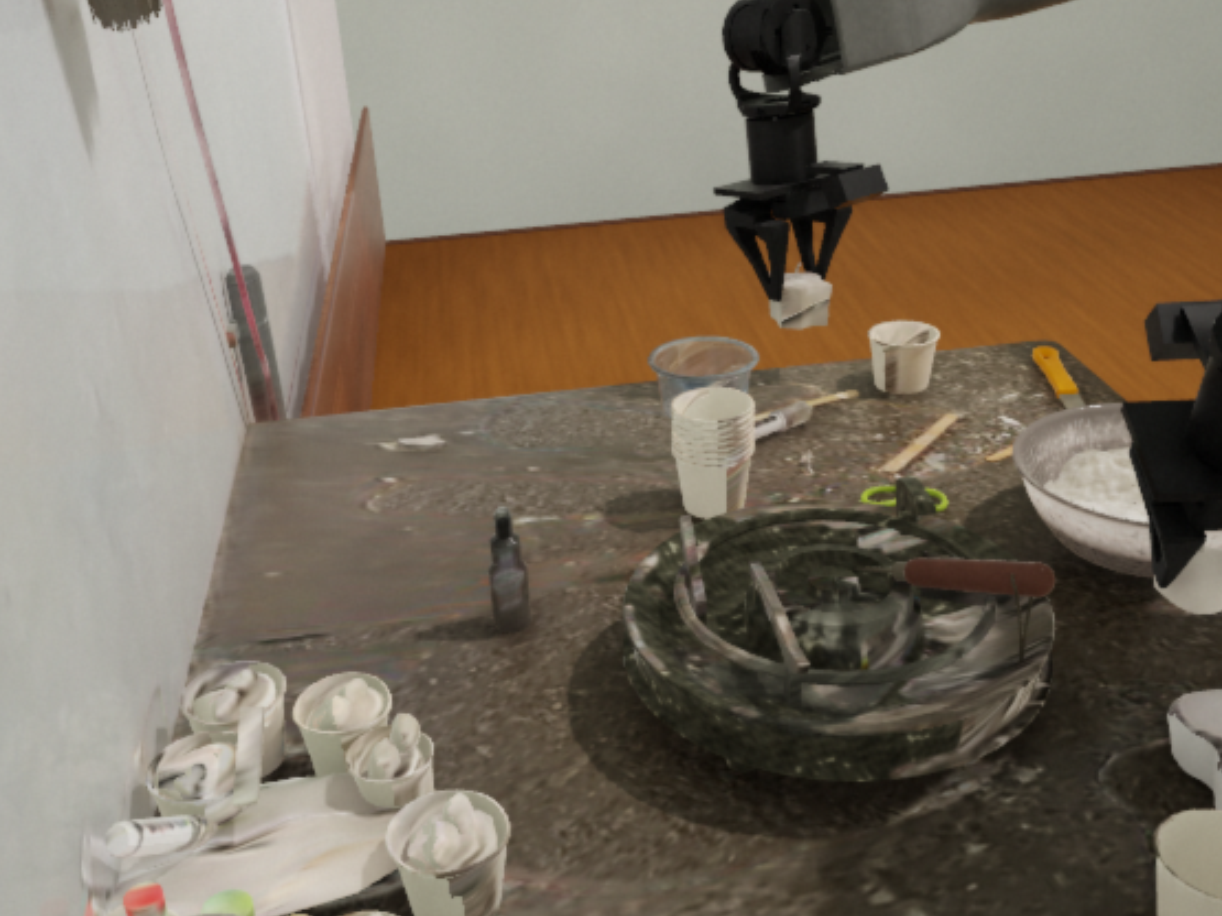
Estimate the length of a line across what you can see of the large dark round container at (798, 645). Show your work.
Physical size ≈ 24.5 cm
Edges: (627, 676), (1049, 602)
Size in the image = √((1049 - 627)² + (676 - 602)²) = 428 px
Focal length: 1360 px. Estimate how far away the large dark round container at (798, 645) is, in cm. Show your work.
Distance from the camera = focal length × physical size / size in the image = 1360 × 24.5 / 428 = 77.9 cm
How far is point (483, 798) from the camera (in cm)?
67.4
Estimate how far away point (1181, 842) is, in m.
0.633
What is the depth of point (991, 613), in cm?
75.0
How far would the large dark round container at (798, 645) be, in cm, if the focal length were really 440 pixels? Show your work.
Distance from the camera = focal length × physical size / size in the image = 440 × 24.5 / 428 = 25.2 cm
